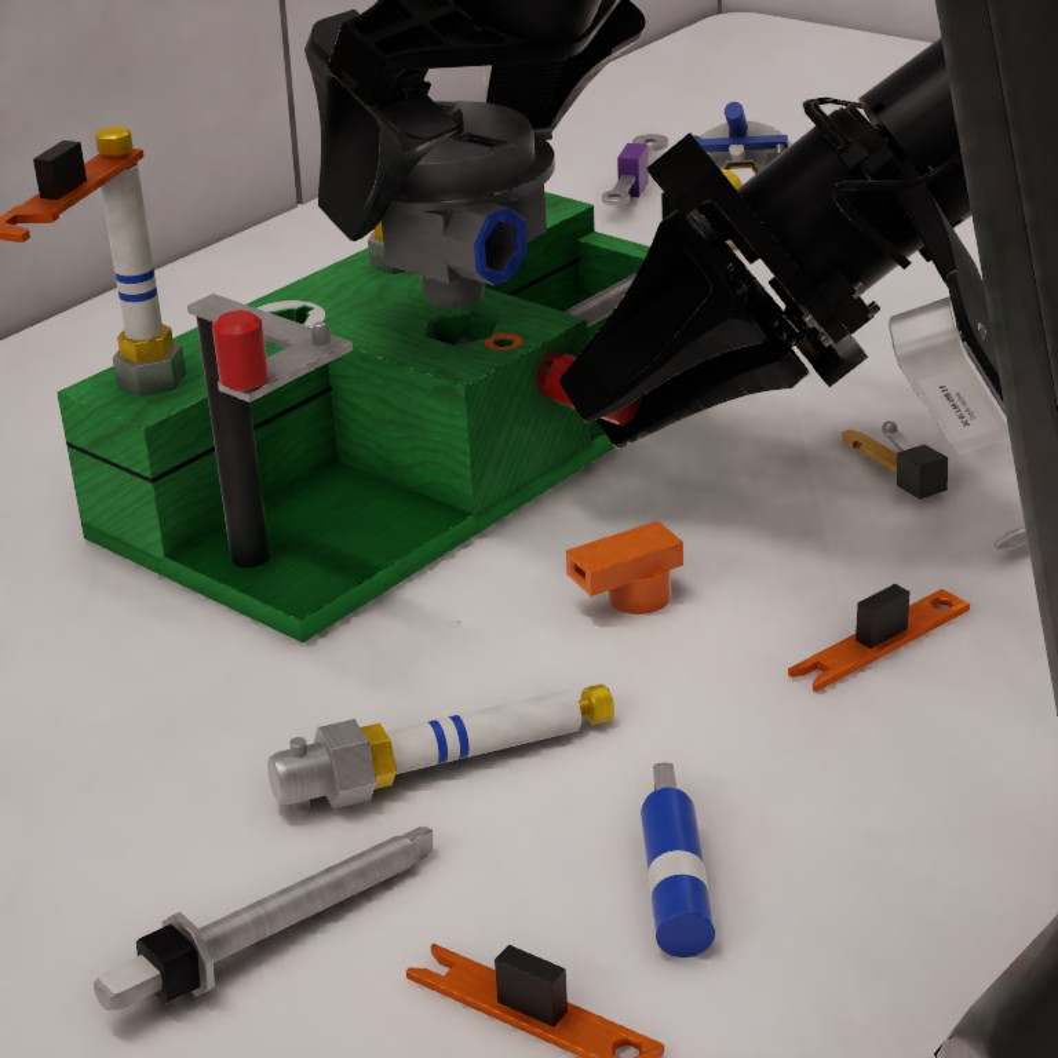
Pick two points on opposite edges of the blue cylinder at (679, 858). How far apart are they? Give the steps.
Real size: about 1.6 cm
Edges: (646, 863), (702, 856)
Size in the image = sqrt((702 - 646)^2 + (863 - 856)^2) = 56 px
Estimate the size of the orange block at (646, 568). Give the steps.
Real size: about 3.8 cm
Edges: (583, 589), (683, 557)
Size in the image = sqrt((683 - 583)^2 + (589 - 557)^2) = 105 px
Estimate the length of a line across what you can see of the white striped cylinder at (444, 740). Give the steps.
Real size: about 11.2 cm
Edges: (269, 781), (612, 701)
Size in the image = sqrt((612 - 269)^2 + (781 - 701)^2) = 352 px
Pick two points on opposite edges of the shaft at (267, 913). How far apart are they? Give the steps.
Real size: about 10.9 cm
Edges: (97, 999), (432, 831)
Size in the image = sqrt((432 - 97)^2 + (999 - 831)^2) = 375 px
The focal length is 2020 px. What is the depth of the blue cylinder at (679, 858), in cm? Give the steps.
Depth = focal length * real size / size in the image = 2020 * 1.6 / 56 = 57.7 cm
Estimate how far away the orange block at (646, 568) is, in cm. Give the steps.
Depth = focal length * real size / size in the image = 2020 * 3.8 / 105 = 73.1 cm
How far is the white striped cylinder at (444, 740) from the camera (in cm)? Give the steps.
Depth = focal length * real size / size in the image = 2020 * 11.2 / 352 = 64.3 cm
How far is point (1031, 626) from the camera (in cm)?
67.8
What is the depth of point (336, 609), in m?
0.695
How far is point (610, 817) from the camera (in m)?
0.601
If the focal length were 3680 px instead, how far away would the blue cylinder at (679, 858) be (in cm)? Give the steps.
Depth = focal length * real size / size in the image = 3680 * 1.6 / 56 = 105.1 cm
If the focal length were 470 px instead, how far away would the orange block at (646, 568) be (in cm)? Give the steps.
Depth = focal length * real size / size in the image = 470 * 3.8 / 105 = 17.0 cm
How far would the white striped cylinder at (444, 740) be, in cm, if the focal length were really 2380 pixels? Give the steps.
Depth = focal length * real size / size in the image = 2380 * 11.2 / 352 = 75.7 cm
